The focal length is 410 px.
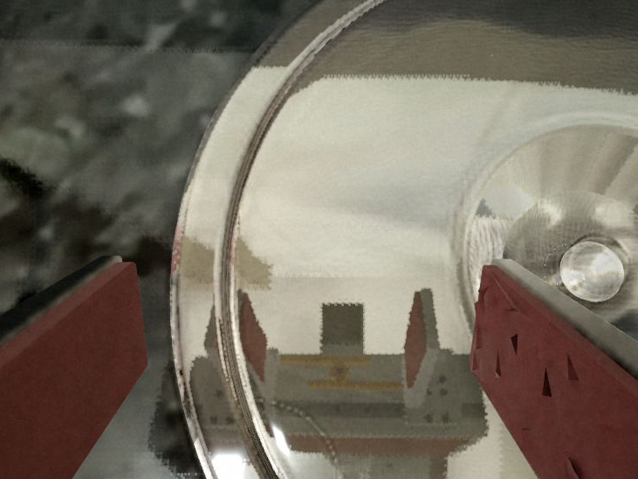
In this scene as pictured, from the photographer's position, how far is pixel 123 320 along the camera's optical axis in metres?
0.07

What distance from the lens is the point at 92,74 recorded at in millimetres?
125

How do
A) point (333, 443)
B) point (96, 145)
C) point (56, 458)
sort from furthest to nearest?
point (96, 145) > point (333, 443) > point (56, 458)

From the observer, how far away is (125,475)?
0.10 metres

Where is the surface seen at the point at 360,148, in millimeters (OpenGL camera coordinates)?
(11, 25, -115)

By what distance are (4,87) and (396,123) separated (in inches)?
4.58

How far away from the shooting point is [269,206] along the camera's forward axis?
0.11 metres

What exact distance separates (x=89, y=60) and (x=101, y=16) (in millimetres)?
16

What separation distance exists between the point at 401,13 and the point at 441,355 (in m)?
0.10

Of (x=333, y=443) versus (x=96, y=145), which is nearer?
(x=333, y=443)

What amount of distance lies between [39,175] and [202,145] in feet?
0.15

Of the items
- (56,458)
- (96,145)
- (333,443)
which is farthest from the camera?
(96,145)

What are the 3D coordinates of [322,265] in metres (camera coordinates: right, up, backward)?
(0.001, -0.007, -0.108)

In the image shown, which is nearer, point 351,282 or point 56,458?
point 56,458

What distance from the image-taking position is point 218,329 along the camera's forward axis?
10.8cm

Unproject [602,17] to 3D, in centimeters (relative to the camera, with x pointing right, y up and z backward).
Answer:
(8.6, 6.7, -12.6)

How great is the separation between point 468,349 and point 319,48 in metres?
0.10

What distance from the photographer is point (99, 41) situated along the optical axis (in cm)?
12.7

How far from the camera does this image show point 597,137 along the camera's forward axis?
117mm

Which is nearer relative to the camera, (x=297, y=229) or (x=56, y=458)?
(x=56, y=458)

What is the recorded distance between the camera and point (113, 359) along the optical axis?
65 mm

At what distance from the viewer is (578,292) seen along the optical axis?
0.11 metres

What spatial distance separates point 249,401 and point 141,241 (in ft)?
0.17
